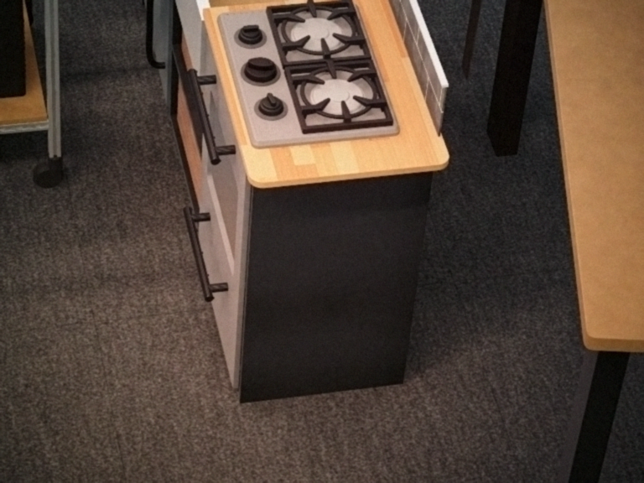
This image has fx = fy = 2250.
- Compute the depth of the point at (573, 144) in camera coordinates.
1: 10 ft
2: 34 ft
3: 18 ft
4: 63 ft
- 1: 10 ft
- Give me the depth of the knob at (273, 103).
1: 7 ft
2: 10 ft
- 2: 10 ft
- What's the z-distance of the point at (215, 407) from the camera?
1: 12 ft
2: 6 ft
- 1: 12 ft
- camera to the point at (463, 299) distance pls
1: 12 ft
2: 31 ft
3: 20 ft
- 1: 12 ft
